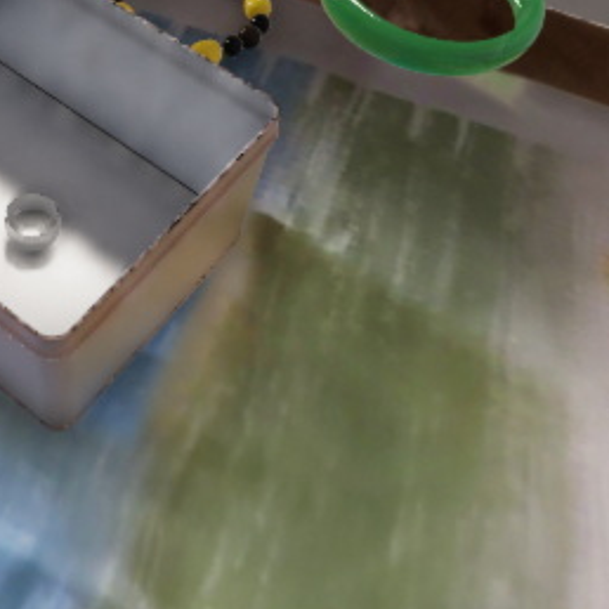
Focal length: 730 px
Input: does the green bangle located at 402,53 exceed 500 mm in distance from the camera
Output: no
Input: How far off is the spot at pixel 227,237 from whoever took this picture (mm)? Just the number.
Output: 252
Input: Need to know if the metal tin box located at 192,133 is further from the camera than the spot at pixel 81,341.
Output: yes
